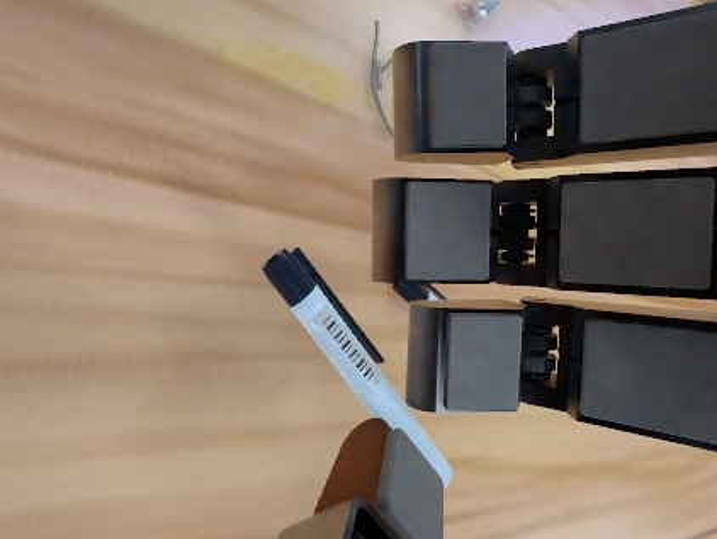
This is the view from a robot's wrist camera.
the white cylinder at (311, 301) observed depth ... 4.4 inches
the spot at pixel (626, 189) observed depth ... 4.0 inches
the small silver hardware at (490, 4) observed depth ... 8.7 inches
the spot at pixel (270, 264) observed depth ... 4.3 inches
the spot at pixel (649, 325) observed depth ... 4.1 inches
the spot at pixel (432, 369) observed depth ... 4.6 inches
